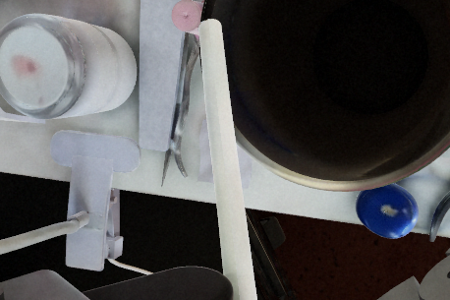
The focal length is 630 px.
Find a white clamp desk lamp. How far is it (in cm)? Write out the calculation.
Location: (81, 150)
Edges: (80, 268), (97, 133)
Apparent span = √((97 − 80)² + (268 − 133)²) = 136 px
Actual span ≈ 8.5 cm
Distance from the camera = focal length × actual span ÷ apparent span = 630 × 8.5 ÷ 136 = 39.4 cm
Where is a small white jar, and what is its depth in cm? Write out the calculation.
Location: (105, 95)
Edges: (102, 27), (103, 111)
Apparent span = √((103 − 102)² + (111 − 27)²) = 84 px
Actual span ≈ 4.7 cm
Distance from the camera = focal length × actual span ÷ apparent span = 630 × 4.7 ÷ 84 = 35.2 cm
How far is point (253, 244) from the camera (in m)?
0.899
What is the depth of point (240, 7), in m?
0.221
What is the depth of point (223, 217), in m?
0.130
